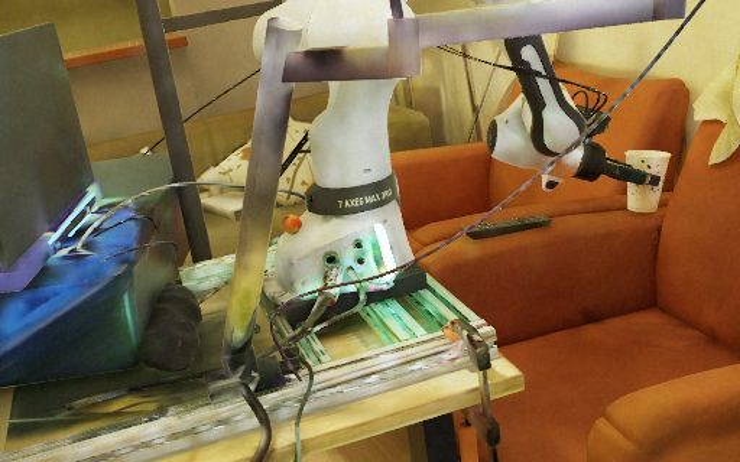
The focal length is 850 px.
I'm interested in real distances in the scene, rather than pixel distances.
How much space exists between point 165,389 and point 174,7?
88.26 inches

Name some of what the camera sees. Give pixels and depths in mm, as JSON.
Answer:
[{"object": "white paper cup", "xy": [640, 195], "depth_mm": 1680}, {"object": "remote control", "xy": [538, 223], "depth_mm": 1616}]

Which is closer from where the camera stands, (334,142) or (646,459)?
(646,459)

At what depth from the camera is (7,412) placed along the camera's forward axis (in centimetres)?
110.4

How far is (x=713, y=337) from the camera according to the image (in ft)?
5.08

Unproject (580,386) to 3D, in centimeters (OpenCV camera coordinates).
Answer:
(35.8, 26.5, 144.0)

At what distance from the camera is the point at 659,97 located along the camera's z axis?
5.968 feet

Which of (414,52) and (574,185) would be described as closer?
(414,52)

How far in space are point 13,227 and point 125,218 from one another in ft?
0.73

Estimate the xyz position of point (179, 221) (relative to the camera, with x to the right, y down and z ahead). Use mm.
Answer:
(-339, -17, 1507)

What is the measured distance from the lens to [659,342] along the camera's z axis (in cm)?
155.5

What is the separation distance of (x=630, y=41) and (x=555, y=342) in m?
0.81

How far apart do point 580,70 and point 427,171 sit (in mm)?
478

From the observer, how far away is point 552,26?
701 millimetres

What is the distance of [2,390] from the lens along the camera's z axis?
1165 mm

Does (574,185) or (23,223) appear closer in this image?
(23,223)

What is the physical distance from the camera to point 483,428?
3.273 ft

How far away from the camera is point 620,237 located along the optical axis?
166.5 centimetres
